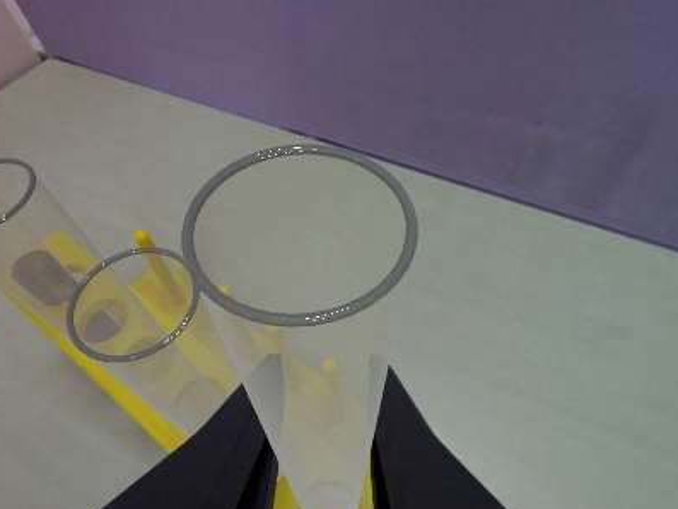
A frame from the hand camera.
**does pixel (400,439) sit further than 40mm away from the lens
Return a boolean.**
true

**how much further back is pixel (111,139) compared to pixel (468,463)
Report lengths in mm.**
It's 172mm deeper.

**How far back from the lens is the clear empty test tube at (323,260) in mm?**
That's 58mm.

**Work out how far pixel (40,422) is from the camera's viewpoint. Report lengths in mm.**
That's 266mm.

